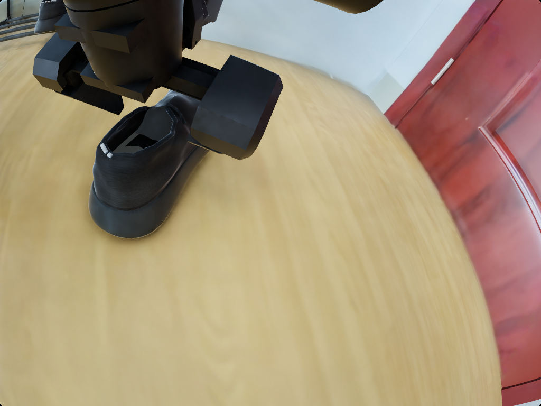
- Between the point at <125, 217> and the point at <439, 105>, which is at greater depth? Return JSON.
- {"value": "point at <439, 105>"}
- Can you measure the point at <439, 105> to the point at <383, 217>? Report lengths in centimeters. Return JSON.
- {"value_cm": 47.0}
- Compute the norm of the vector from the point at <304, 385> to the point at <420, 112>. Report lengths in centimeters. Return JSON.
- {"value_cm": 75.8}
